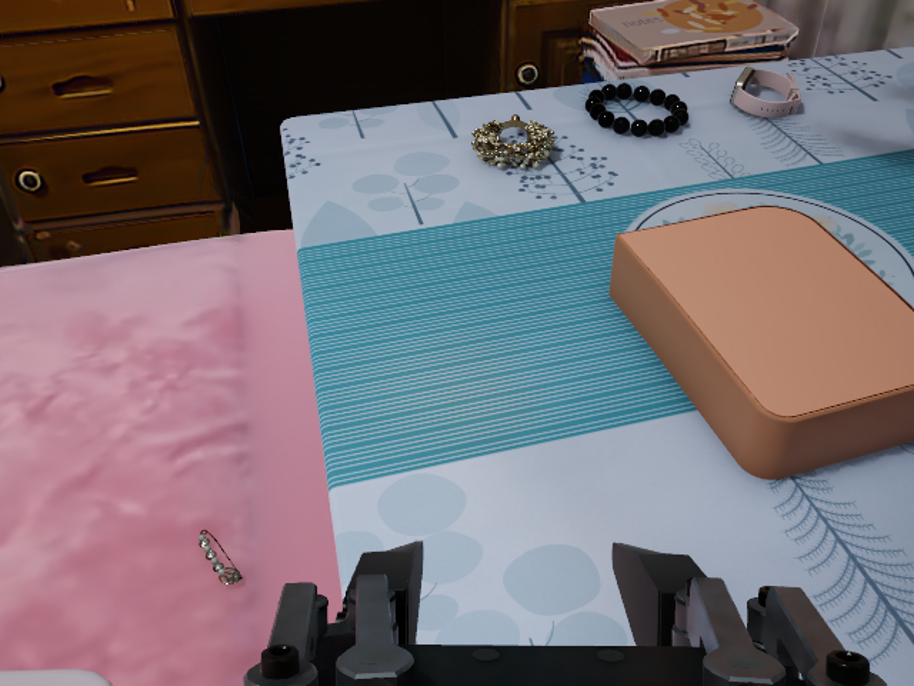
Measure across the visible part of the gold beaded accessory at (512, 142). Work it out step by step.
Real size ≈ 6.9 cm
Edge pixels: (471, 142), (553, 142)
Size in pixels = 553 − 471 = 82 px
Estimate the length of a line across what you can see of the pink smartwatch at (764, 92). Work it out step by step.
Real size ≈ 6.0 cm
Edge pixels: (734, 88), (801, 99)
Size in pixels = √((801 − 734)² + (99 − 88)²) = 68 px
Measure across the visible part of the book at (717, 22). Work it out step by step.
Real size ≈ 25.8 cm
Edge pixels: (607, 39), (779, 14)
Size in pixels = √((779 − 607)² + (39 − 14)²) = 174 px
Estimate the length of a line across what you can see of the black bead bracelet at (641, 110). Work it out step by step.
Real size ≈ 9.4 cm
Edge pixels: (585, 102), (688, 118)
Size in pixels = √((688 − 585)² + (118 − 102)²) = 104 px
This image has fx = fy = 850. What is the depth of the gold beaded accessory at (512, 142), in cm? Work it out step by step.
Depth = focal length × real size ÷ size in pixels = 850 × 6.9 ÷ 82 = 71.5 cm
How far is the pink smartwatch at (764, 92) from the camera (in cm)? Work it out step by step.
Depth = focal length × real size ÷ size in pixels = 850 × 6.0 ÷ 68 = 75.0 cm
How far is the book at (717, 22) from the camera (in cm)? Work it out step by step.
Depth = focal length × real size ÷ size in pixels = 850 × 25.8 ÷ 174 = 126.0 cm
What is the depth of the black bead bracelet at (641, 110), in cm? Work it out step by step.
Depth = focal length × real size ÷ size in pixels = 850 × 9.4 ÷ 104 = 76.8 cm
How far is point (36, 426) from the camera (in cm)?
67.5
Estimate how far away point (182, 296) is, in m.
0.792
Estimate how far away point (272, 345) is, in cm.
74.3
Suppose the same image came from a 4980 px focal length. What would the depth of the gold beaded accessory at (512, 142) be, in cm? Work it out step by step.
Depth = focal length × real size ÷ size in pixels = 4980 × 6.9 ÷ 82 = 419.0 cm
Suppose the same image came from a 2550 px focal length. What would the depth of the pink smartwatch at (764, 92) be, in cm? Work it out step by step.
Depth = focal length × real size ÷ size in pixels = 2550 × 6.0 ÷ 68 = 225.0 cm
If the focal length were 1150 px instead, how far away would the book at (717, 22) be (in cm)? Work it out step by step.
Depth = focal length × real size ÷ size in pixels = 1150 × 25.8 ÷ 174 = 170.5 cm
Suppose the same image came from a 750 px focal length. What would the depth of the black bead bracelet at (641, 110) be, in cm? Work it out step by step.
Depth = focal length × real size ÷ size in pixels = 750 × 9.4 ÷ 104 = 67.8 cm
